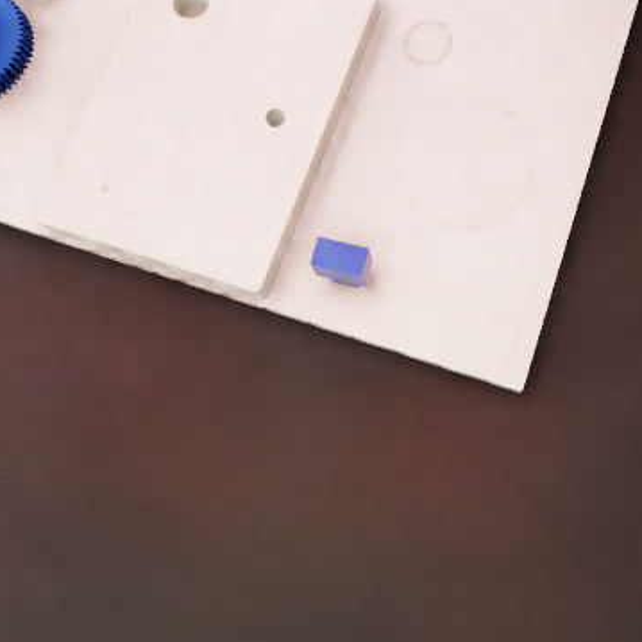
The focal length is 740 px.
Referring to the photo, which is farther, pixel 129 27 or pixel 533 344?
pixel 129 27

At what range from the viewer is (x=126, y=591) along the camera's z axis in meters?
0.308

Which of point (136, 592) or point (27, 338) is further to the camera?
point (27, 338)

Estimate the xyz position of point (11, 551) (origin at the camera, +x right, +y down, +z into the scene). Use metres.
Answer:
(-0.122, 0.092, 0.319)

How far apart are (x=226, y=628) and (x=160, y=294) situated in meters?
0.139

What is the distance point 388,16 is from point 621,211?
0.460 ft

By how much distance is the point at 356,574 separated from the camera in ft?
0.968

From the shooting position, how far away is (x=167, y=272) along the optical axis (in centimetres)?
32.8

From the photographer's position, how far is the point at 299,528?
0.302m

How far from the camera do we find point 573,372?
0.978 feet

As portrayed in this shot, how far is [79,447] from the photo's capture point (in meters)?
0.324

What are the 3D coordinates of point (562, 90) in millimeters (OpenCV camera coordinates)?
(108, -103, 319)

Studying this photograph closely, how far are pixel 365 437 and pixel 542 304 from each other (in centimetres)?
9.1

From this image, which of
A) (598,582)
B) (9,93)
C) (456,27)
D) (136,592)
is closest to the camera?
(598,582)

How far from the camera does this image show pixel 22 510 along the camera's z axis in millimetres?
322

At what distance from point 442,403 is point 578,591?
8.7cm

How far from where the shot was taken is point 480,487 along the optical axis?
0.295 m
